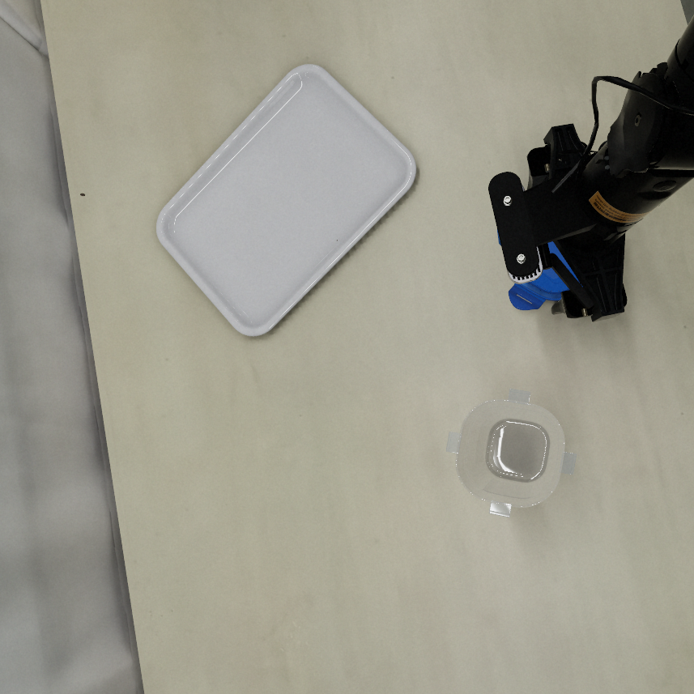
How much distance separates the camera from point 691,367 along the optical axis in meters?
0.552

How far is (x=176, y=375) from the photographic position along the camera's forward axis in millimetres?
709

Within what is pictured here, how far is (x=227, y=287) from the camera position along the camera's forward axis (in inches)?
27.68

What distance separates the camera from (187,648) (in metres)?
0.657

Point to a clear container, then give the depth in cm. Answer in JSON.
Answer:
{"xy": [525, 456], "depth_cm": 58.0}

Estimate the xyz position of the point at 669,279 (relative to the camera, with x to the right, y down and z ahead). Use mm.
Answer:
(300, -62, 570)

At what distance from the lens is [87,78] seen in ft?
2.637

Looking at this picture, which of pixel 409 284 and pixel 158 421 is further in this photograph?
pixel 158 421

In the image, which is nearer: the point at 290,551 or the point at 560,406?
the point at 560,406

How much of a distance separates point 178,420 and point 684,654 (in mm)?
551

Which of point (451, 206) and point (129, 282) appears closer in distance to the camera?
point (451, 206)

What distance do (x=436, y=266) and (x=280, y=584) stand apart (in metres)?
0.363

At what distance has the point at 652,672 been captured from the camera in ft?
1.712

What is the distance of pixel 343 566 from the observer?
620 millimetres

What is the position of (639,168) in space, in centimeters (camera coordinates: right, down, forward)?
(17.4, -10.5, 37.0)

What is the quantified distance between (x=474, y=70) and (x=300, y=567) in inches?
21.23

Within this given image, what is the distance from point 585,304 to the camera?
19.85 inches

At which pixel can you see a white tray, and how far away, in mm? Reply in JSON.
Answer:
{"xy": [296, 215], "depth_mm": 691}

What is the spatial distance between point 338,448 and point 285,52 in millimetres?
441
